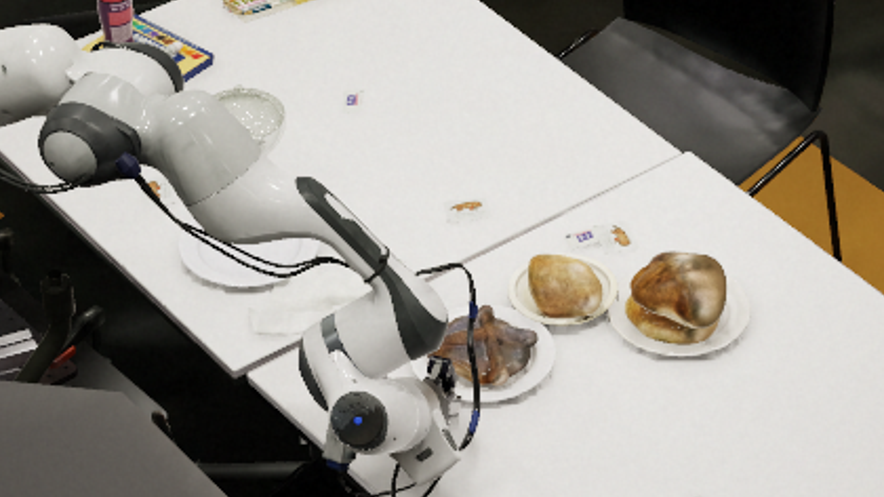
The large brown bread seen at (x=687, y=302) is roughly 0.12 m across.
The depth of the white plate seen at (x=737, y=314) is 4.10 m.
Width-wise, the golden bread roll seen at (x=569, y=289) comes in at 0.10 m.
